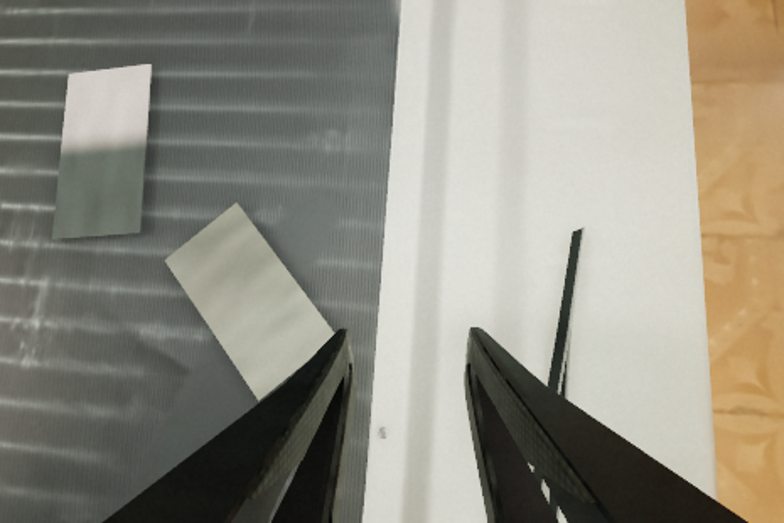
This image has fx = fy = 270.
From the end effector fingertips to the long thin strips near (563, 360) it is 7.7 cm.
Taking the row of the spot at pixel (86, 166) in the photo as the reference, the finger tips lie below it.
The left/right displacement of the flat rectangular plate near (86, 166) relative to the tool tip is 18.5 cm to the left.
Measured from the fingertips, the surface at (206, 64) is 20.4 cm away.
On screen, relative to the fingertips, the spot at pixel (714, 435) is lower.
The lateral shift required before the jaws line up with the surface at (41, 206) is 21.6 cm to the left.
